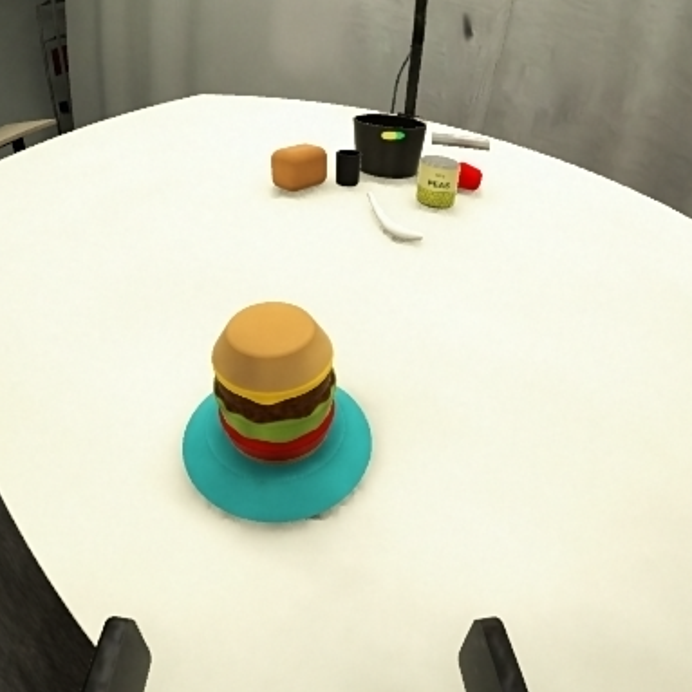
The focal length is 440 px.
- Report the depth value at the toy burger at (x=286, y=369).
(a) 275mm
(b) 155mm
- b
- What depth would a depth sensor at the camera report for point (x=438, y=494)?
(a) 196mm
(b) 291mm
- a
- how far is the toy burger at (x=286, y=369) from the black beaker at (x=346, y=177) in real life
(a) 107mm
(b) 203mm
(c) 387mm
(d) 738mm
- c
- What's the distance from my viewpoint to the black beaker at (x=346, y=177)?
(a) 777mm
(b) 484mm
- b
